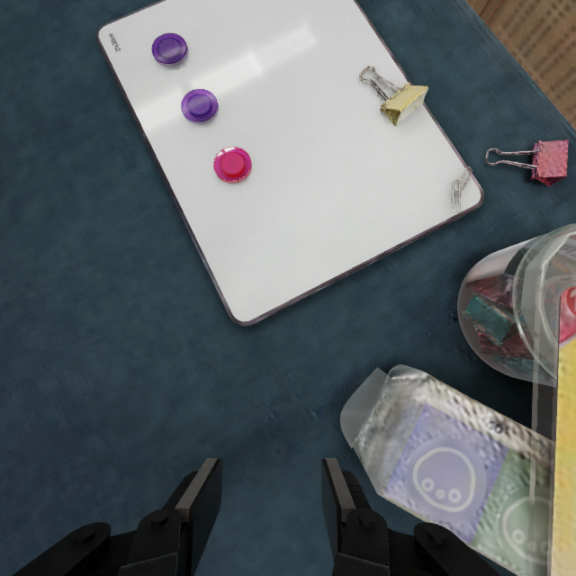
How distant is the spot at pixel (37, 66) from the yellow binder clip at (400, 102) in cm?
The distance from the yellow binder clip at (400, 102) to the spot at pixel (37, 66) is 31.9 centimeters.
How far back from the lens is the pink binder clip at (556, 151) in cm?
The distance from the camera to the pink binder clip at (556, 151) is 20.7 centimeters.
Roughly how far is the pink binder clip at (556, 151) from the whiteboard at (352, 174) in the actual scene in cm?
The real-world distance between the pink binder clip at (556, 151) and the whiteboard at (352, 174) is approximately 16.2 centimeters.
